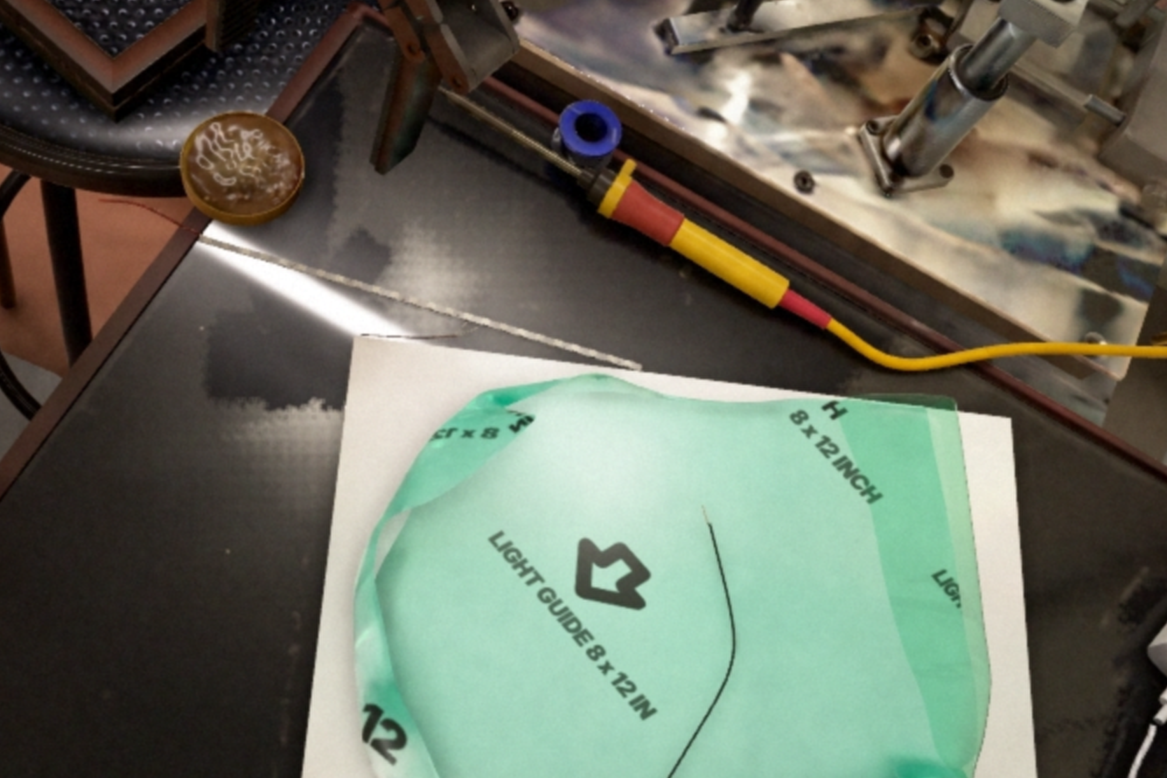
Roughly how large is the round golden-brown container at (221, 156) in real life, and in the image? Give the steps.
Physical size: about 5.2 cm
Edges: (180, 168), (303, 168)
Size in pixels = 303 - 180 = 123 px
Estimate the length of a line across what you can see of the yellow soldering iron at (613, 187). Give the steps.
Physical size: about 2.8 cm
Edges: (598, 208), (633, 161)
Size in pixels = sqrt((633 - 598)^2 + (208 - 161)^2) = 59 px
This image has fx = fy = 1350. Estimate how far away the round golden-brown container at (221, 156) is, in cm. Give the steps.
Distance = focal length * physical size / size in pixels = 1350 * 5.2 / 123 = 57.1 cm
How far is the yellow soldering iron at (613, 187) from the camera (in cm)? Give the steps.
Distance = focal length * physical size / size in pixels = 1350 * 2.8 / 59 = 64.1 cm
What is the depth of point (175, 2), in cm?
82.6
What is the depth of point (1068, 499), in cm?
63.6
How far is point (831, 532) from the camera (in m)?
0.60
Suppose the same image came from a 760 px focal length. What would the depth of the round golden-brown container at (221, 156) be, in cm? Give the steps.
Distance = focal length * physical size / size in pixels = 760 * 5.2 / 123 = 32.1 cm
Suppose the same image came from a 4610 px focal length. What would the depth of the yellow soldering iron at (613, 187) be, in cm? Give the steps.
Distance = focal length * physical size / size in pixels = 4610 * 2.8 / 59 = 218.8 cm
